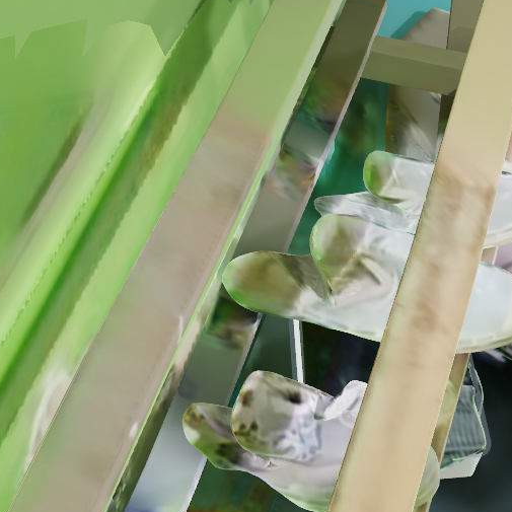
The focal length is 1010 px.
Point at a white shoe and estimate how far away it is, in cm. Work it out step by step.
Position in the image: (344, 292)
Edges: (302, 320), (327, 213)
Size in the image = √((327 - 302)² + (320 - 213)²) = 110 px
Physical size ≈ 9.1 cm
Distance = focal length · physical size / size in the image = 1010 · 9.1 / 110 = 83.6 cm
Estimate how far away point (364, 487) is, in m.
0.53
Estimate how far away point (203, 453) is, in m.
0.73
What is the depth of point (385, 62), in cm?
103.1
